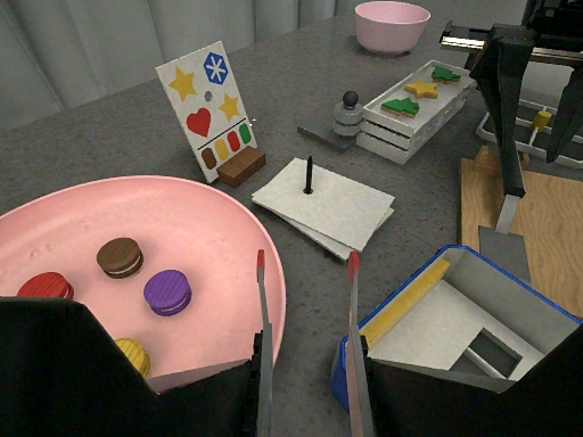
In the actual world, the card near [337, 249] is how far from the point at [539, 188] (mm)? approximately 211 mm
Which one is more in the foreground, the card near [337, 249] or the pink bowl near [387, 25]? the card
Tell me whether the tree near [443, 79] is closer to the camera than the point at [359, 57]. yes
